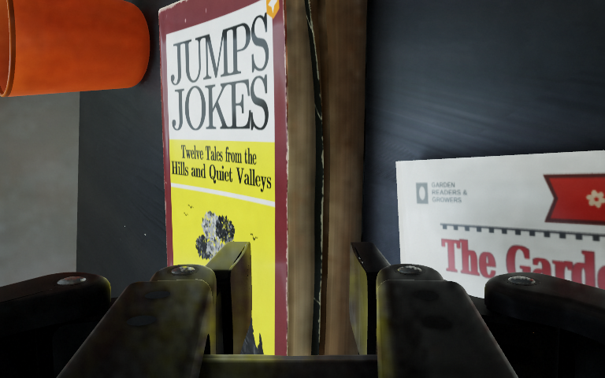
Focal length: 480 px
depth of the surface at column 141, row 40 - 12.3 inches
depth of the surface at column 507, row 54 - 5.5 inches
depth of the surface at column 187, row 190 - 9.1 inches
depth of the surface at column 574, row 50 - 4.9 inches
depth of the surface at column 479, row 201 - 5.4 inches
